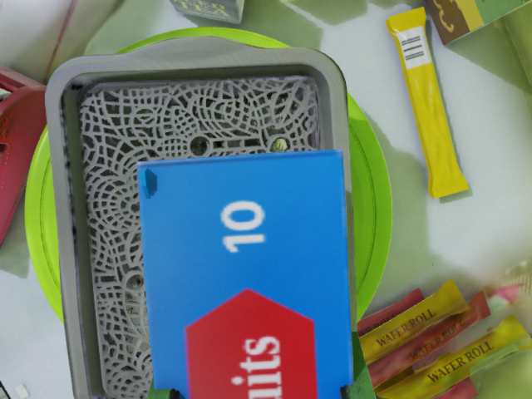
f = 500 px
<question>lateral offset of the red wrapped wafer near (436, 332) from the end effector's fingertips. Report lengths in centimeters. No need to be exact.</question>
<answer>right 17 cm</answer>
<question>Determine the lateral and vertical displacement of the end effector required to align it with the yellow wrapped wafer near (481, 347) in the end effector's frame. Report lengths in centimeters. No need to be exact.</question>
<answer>right 21 cm, down 18 cm</answer>
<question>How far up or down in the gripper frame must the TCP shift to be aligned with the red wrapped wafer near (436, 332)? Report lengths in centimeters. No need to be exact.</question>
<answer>down 18 cm</answer>
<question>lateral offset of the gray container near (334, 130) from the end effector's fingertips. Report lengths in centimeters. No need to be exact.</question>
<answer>right 5 cm</answer>
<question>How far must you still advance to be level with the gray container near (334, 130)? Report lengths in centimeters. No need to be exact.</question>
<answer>~18 cm</answer>
